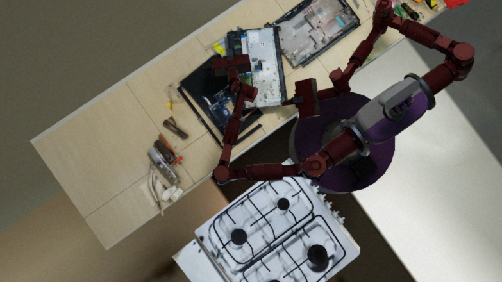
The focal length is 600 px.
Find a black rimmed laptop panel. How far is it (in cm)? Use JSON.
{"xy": [315, 58], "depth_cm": 277.8}
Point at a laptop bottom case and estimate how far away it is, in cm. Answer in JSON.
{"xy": [307, 40], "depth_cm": 278.4}
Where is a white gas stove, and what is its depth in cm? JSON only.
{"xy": [211, 238], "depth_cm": 281.3}
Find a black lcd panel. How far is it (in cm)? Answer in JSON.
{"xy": [205, 84], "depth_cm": 277.2}
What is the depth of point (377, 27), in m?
2.57
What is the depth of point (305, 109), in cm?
260.7
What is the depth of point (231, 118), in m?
2.46
